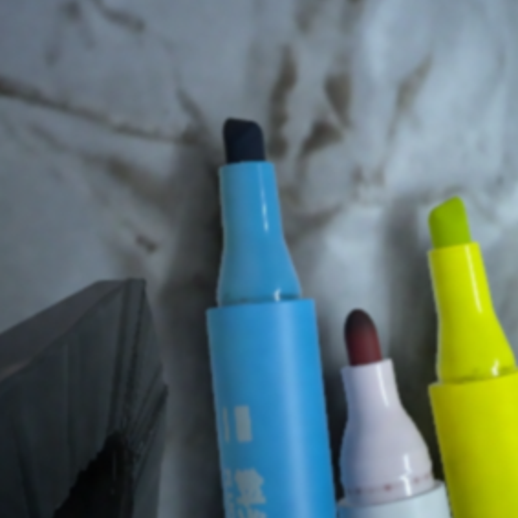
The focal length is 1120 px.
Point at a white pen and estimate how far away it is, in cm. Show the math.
Location: (394, 465)
Endpoints: (340, 473), (429, 456)
Size in pixels = √((429 − 340)² + (473 − 456)²) = 91 px
True size ≈ 1.3 cm
Distance = focal length × true size ÷ size in pixels = 1120 × 1.3 ÷ 91 = 16.0 cm
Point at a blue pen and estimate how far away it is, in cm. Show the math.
Location: (246, 366)
Endpoints: (212, 371), (320, 360)
Size in pixels = √((320 − 212)² + (371 − 360)²) = 109 px
True size ≈ 1.5 cm
Distance = focal length × true size ÷ size in pixels = 1120 × 1.5 ÷ 109 = 15.4 cm
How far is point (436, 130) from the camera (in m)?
0.174
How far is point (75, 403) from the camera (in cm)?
7.4
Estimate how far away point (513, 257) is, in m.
0.176
